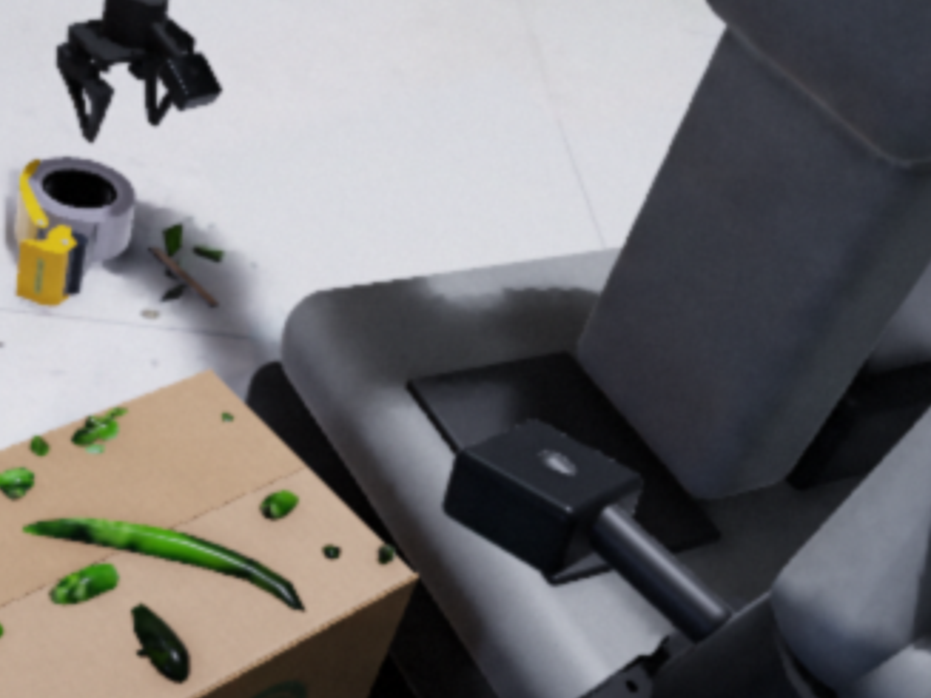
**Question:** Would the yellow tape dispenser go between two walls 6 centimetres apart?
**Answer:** no

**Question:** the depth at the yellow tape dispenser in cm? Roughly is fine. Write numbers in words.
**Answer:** one hundred twenty-eight centimetres

